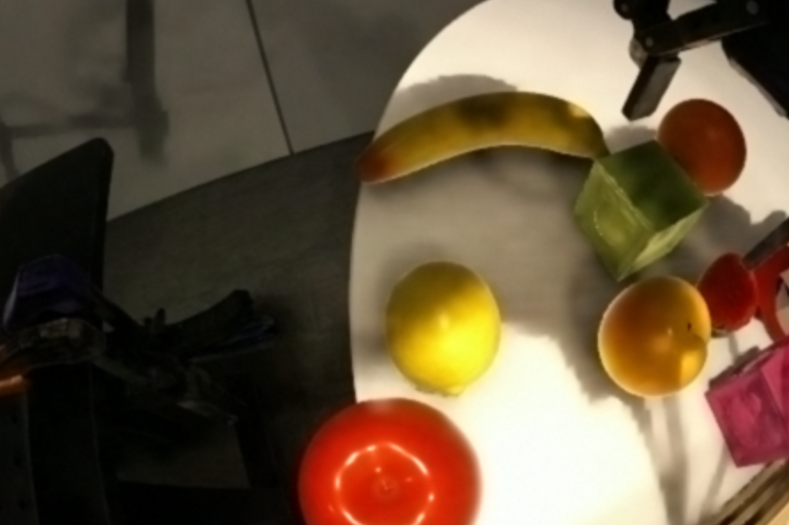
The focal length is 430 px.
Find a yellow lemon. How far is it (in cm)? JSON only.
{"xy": [425, 322], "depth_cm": 17.1}
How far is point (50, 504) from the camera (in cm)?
15.1
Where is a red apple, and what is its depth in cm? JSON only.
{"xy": [425, 494], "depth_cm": 12.1}
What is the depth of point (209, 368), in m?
0.95
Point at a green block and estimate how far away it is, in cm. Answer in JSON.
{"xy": [643, 227], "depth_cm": 20.1}
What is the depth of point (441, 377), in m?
0.17
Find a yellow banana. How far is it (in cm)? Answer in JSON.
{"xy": [457, 129], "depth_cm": 25.3}
